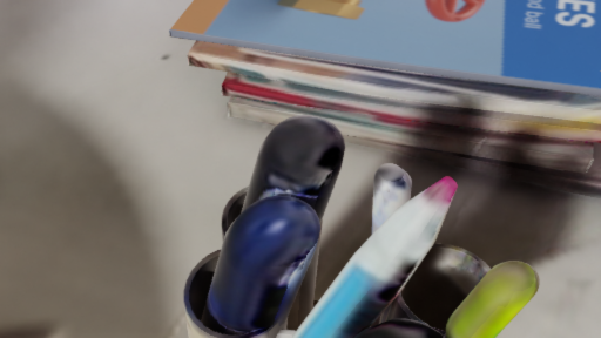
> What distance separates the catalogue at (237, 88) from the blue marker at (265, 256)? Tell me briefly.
21.6 cm or so.
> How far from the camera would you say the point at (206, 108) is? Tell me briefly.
The depth is 36.5 cm.
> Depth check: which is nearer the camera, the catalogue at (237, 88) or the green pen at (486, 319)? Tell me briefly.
The green pen, by the look of it.
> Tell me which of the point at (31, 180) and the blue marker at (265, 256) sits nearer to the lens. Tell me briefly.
the blue marker at (265, 256)
